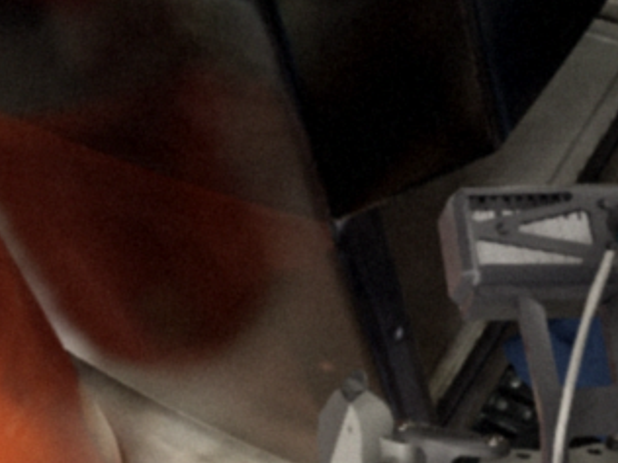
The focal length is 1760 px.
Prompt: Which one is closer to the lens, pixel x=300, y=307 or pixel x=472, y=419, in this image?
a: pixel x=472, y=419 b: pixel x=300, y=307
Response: b

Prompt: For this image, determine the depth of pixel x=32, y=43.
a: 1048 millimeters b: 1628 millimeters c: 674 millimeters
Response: c

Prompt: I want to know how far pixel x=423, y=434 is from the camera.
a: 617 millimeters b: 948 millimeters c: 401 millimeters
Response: a

